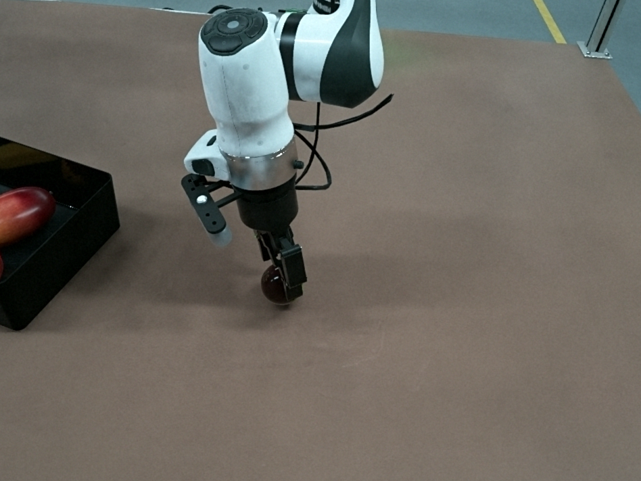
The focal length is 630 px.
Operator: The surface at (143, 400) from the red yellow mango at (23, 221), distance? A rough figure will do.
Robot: 0.33 meters
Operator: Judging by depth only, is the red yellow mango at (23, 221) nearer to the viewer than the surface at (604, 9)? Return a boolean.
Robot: true
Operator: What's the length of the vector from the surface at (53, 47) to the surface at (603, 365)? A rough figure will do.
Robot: 1.21 meters
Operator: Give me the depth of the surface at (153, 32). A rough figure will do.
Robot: 1.43 meters
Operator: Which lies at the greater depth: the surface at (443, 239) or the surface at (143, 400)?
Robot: the surface at (443, 239)
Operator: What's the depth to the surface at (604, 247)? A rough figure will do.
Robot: 1.04 meters
